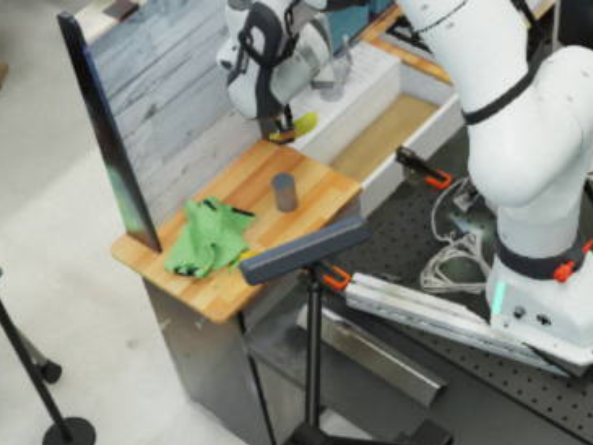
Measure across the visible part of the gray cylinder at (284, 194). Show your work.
True size ≈ 7.2 cm
Opposite edges: (281, 174), (288, 212)
Apparent size = √((288 - 281)² + (212 - 174)²) = 39 px
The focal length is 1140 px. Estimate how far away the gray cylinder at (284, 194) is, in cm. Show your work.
Depth = focal length × true size / apparent size = 1140 × 7.2 / 39 = 210.5 cm
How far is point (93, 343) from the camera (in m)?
2.701
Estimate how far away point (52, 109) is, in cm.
321.2
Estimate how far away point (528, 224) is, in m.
1.518
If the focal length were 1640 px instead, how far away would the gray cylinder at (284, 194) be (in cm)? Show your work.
Depth = focal length × true size / apparent size = 1640 × 7.2 / 39 = 302.8 cm
